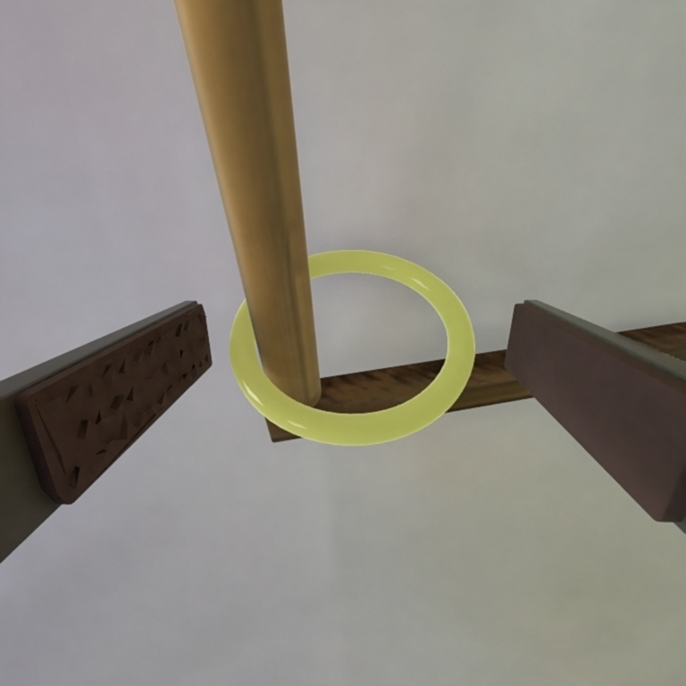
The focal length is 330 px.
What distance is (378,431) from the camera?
0.077 metres

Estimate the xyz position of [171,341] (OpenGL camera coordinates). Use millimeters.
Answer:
(-41, 0, -79)

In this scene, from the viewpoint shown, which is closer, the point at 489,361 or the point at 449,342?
the point at 449,342

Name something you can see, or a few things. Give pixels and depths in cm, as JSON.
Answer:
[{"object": "yellow bracelet", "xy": [263, 402], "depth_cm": 8.2}]

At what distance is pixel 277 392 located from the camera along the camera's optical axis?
3.28 inches

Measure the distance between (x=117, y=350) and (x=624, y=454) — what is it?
89 mm

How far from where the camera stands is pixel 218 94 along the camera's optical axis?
0.056 metres

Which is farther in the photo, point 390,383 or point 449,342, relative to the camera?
point 390,383

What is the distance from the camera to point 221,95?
2.21 inches

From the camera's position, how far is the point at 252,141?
6.0 cm

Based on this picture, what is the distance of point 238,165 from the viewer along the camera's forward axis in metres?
0.063

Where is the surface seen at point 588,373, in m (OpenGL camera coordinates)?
(0.045, -0.006, -0.061)

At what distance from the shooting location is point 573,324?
0.231 ft

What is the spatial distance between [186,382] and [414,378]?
73mm

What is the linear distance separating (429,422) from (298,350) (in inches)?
1.55

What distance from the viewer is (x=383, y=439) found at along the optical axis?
78 mm

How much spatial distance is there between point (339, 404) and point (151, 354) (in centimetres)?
5.9

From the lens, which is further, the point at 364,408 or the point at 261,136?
the point at 364,408
